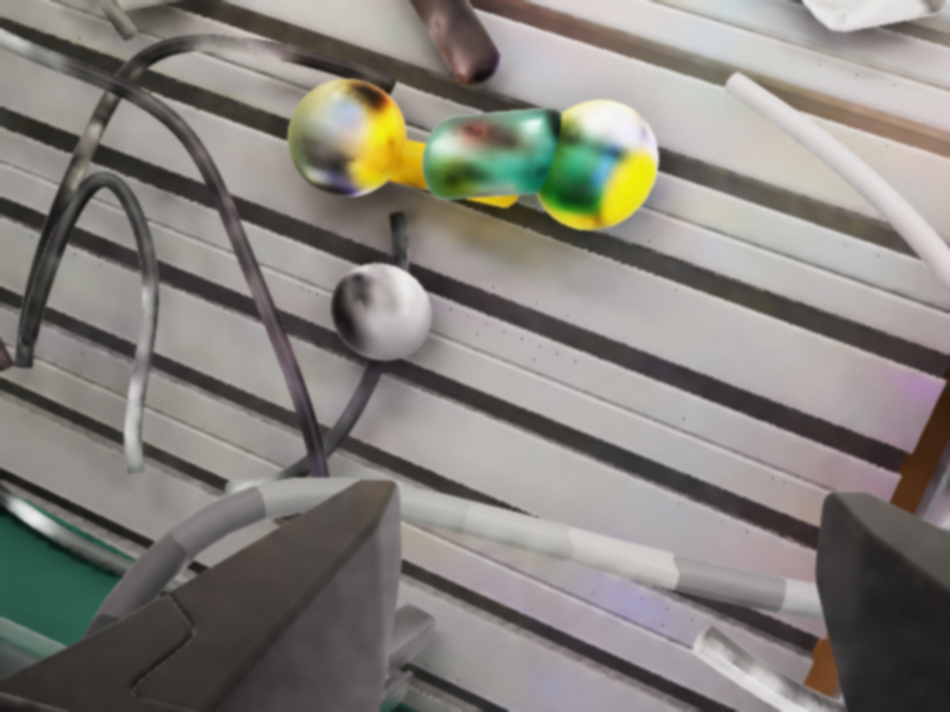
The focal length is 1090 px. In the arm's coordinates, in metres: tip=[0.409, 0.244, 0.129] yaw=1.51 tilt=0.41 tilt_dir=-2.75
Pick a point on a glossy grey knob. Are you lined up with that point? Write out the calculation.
Glossy grey knob: at (365, 297)
Spot straight below the gripper: (696, 433)
Error right in the picture ≈ -0.095 m
Error up in the picture ≈ 0.038 m
Picture right, in the arm's axes = (cos(yaw), sin(yaw)) = (cos(1.51), sin(1.51)) = (0.061, 0.998)
Picture up, in the arm's axes = (-sin(yaw), cos(yaw)) = (-0.998, 0.061)
Move = error right × picture right + error up × picture up = -0.095 × (0.061, 0.998) + 0.038 × (-0.998, 0.061) = (-0.044, -0.092) m
Target = tip + move = (0.409, 0.244) + (-0.044, -0.092) = (0.365, 0.152) m
Length of the move = √((-0.044)² + (-0.092)²) = 0.102 m
Lined up (within 0.02 m)? 0.102 ≥ 0.02, so no
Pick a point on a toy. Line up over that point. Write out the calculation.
Toy: at (597, 166)
Spot straight below the gripper: (696, 433)
Error right in the picture ≈ -0.027 m
Error up in the picture ≈ 0.075 m
Picture right, in the arm's axes = (cos(yaw), sin(yaw)) = (cos(1.51), sin(1.51)) = (0.061, 0.998)
Picture up, in the arm's axes = (-sin(yaw), cos(yaw)) = (-0.998, 0.061)
Move = error right × picture right + error up × picture up = -0.027 × (0.061, 0.998) + 0.075 × (-0.998, 0.061) = (-0.076, -0.022) m
Target = tip + move = (0.409, 0.244) + (-0.076, -0.022) = (0.333, 0.222) m
Length of the move = √((-0.076)² + (-0.022)²) = 0.079 m
Lined up already (within 0.02 m)? 0.079 ≥ 0.02, so no
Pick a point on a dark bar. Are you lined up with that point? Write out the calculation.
Dark bar: at (484, 60)
Spot straight below the gripper: (696, 433)
Error right in the picture ≈ -0.064 m
Error up in the picture ≈ 0.111 m
Picture right, in the arm's axes = (cos(yaw), sin(yaw)) = (cos(1.51), sin(1.51)) = (0.061, 0.998)
Picture up, in the arm's axes = (-sin(yaw), cos(yaw)) = (-0.998, 0.061)
Move = error right × picture right + error up × picture up = -0.064 × (0.061, 0.998) + 0.111 × (-0.998, 0.061) = (-0.115, -0.057) m
Target = tip + move = (0.409, 0.244) + (-0.115, -0.057) = (0.294, 0.187) m
Length of the move = √((-0.115)² + (-0.057)²) = 0.128 m
Lined up (within 0.02 m)? 0.128 ≥ 0.02, so no
